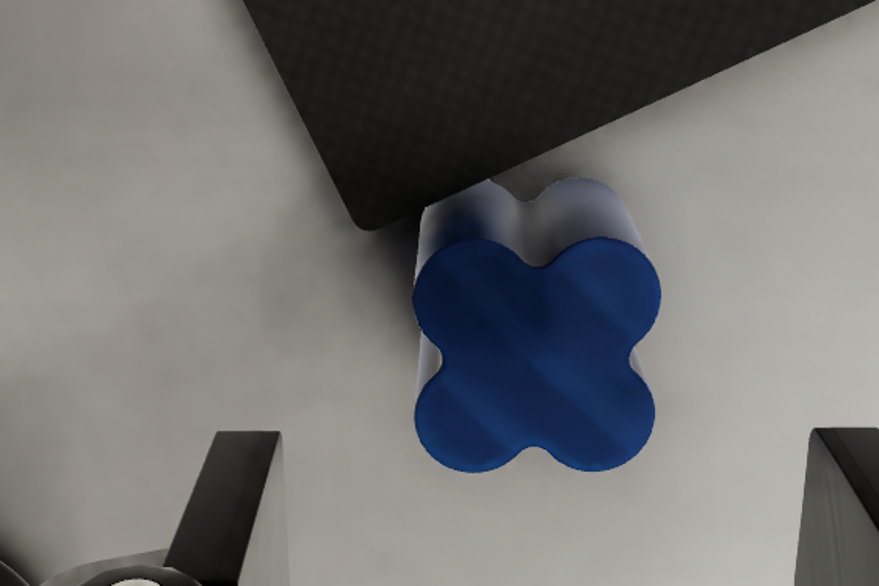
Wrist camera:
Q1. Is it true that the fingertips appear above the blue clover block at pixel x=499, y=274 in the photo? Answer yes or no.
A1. No.

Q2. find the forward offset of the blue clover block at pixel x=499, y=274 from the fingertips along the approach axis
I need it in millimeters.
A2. Roughly 44 mm.

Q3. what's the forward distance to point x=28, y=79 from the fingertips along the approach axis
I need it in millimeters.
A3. Roughly 86 mm.

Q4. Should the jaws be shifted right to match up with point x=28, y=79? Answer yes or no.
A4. No.

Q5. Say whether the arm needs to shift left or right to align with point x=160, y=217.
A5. Left.

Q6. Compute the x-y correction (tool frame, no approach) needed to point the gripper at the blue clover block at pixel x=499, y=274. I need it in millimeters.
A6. Left by 4 mm, then up by 14 mm.

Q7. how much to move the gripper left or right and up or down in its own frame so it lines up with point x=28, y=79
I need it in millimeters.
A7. Left by 79 mm, then up by 35 mm.

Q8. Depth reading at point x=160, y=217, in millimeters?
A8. Roughly 239 mm.

